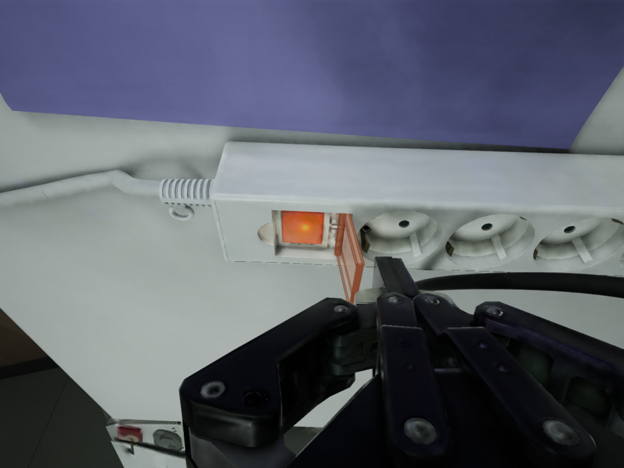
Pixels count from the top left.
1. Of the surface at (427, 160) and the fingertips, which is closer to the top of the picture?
The surface at (427, 160).
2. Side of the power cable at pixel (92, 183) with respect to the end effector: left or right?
Left.
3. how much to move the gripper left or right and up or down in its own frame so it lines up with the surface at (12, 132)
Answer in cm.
17.8cm to the left, 6.0cm up.
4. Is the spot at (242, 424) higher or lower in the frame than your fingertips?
Lower.
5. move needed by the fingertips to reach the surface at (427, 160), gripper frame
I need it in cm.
2.0cm to the right, 4.9cm up, 2.4cm forward.
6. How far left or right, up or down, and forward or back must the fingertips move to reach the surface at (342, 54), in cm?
2.1cm to the left, 9.2cm up, 1.2cm forward.
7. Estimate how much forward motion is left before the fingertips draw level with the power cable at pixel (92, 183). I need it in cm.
Roughly 3.9cm.
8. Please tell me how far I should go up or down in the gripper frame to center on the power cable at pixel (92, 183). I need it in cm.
3.5cm up.
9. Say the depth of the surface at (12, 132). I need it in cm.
Roughly 18.5cm.
